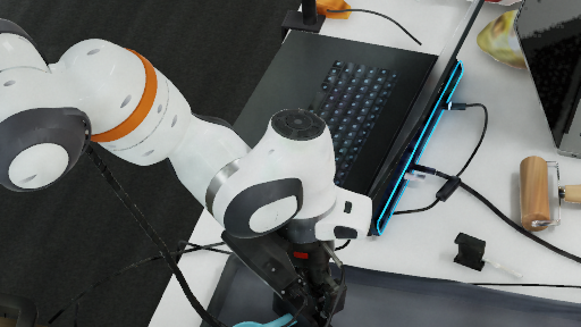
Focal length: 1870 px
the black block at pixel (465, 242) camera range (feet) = 8.8
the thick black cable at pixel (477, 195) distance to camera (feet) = 9.2
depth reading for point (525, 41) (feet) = 9.0
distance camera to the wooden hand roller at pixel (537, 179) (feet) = 9.1
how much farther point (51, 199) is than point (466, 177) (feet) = 3.7
